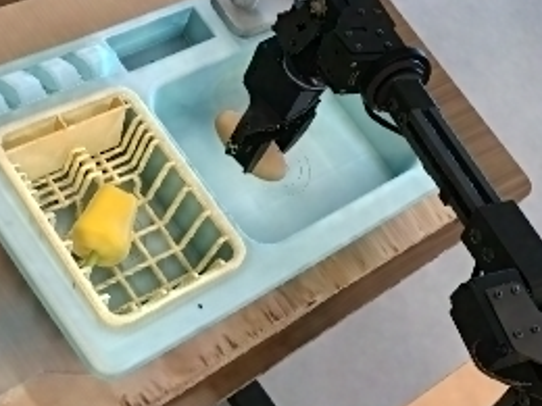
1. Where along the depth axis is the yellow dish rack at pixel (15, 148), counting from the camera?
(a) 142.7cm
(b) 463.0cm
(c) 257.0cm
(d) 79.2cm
d
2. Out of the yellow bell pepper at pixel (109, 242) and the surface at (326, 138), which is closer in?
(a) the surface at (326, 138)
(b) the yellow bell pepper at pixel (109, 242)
b
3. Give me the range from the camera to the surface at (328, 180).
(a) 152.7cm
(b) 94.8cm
b
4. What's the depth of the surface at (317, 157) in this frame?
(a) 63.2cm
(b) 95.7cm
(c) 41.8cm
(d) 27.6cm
b
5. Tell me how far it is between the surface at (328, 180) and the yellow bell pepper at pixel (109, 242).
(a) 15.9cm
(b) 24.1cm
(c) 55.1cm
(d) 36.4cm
b
